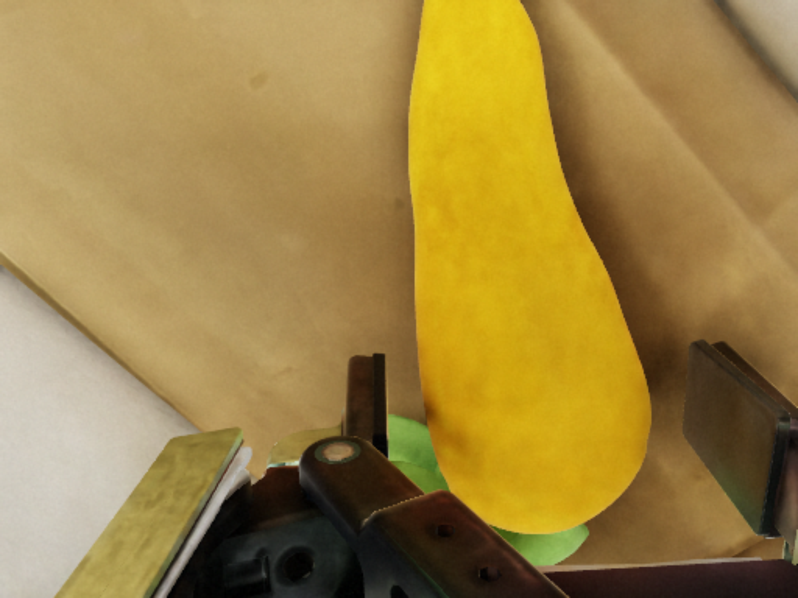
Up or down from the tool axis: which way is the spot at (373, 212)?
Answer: In gripper coordinates, the vertical direction toward the spot at (373, 212) is up.
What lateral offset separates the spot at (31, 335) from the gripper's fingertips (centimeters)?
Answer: 11 centimeters left, more or less.
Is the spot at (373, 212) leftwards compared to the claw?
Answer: yes
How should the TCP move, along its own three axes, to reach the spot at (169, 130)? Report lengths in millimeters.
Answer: You'd move 75 millimeters left, 50 millimeters up and 16 millimeters forward.
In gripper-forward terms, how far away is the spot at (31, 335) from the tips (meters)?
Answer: Around 0.02 meters forward.
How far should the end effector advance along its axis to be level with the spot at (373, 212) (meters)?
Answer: 0.01 meters ahead.
